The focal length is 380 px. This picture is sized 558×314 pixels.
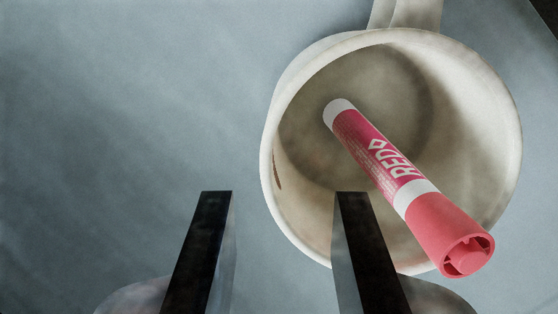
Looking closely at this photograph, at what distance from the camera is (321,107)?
221 mm

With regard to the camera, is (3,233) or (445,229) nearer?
(445,229)

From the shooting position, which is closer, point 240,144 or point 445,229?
point 445,229

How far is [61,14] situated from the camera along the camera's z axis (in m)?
0.21

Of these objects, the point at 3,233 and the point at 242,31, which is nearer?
the point at 242,31

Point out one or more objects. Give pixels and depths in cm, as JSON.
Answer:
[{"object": "pink marker", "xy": [385, 162], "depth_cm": 15.4}]

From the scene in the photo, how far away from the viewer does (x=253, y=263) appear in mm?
255

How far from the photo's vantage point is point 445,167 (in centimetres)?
17.9

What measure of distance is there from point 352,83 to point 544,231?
0.14 meters

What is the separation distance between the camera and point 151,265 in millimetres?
263

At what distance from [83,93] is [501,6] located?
9.70 inches

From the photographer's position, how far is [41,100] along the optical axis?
22.9 cm

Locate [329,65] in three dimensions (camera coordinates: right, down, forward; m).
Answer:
(0.029, -0.053, 0.215)

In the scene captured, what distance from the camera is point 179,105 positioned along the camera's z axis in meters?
0.23

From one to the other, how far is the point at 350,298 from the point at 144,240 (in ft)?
0.72

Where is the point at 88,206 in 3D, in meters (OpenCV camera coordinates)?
(-0.129, 0.033, 0.253)

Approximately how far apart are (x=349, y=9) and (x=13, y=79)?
0.20m

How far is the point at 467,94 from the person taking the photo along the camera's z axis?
148mm
